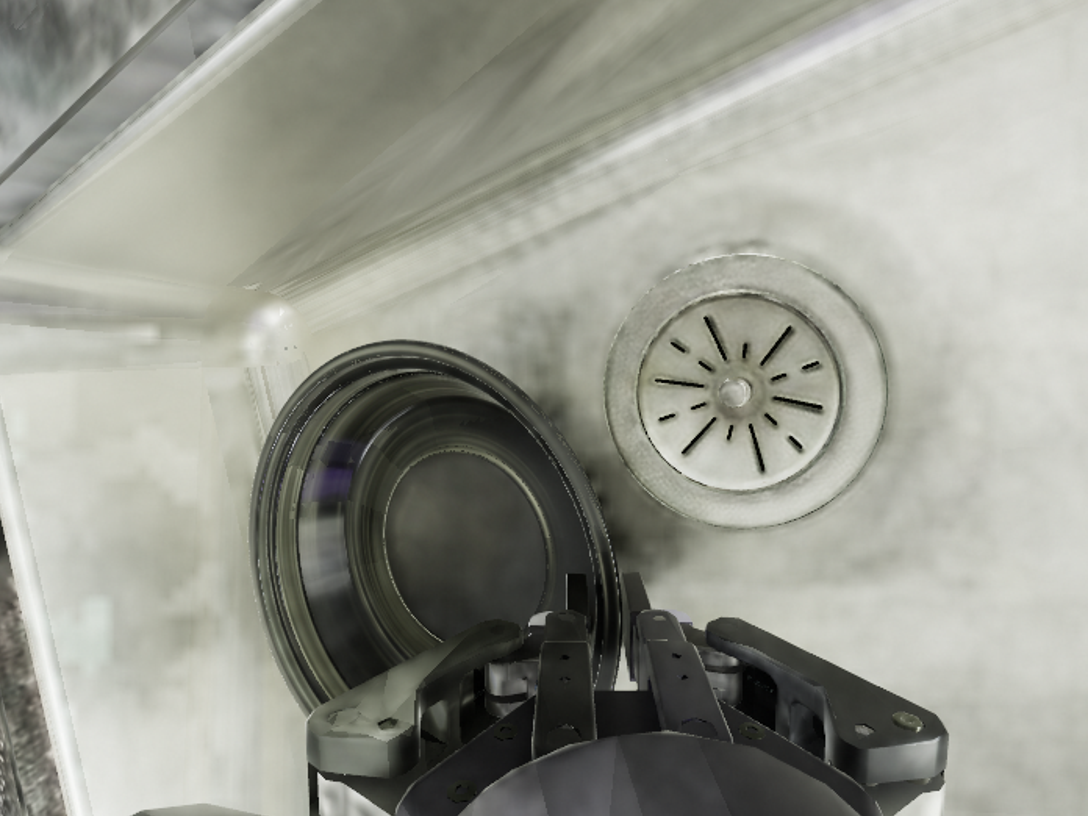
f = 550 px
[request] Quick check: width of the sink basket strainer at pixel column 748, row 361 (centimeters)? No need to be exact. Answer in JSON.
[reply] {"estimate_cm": 9}
